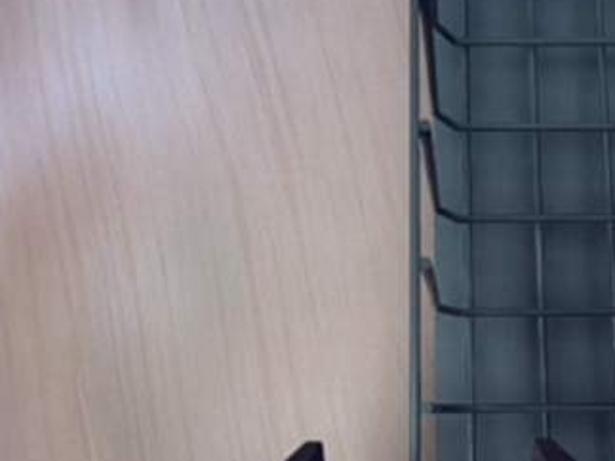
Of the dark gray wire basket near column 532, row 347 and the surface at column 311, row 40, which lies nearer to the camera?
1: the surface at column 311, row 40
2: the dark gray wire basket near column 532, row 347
2
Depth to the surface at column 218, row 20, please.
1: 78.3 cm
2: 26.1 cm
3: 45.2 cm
2
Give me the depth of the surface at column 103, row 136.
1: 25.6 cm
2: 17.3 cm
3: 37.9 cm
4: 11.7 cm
1
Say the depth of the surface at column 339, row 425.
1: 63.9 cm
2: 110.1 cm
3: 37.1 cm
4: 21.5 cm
4
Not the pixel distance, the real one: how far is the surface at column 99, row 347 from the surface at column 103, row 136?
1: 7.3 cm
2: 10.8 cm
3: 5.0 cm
1
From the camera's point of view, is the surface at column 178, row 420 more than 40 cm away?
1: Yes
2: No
2
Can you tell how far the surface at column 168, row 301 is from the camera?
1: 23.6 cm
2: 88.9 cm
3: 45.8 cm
1
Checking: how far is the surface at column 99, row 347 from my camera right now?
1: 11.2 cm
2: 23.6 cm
2
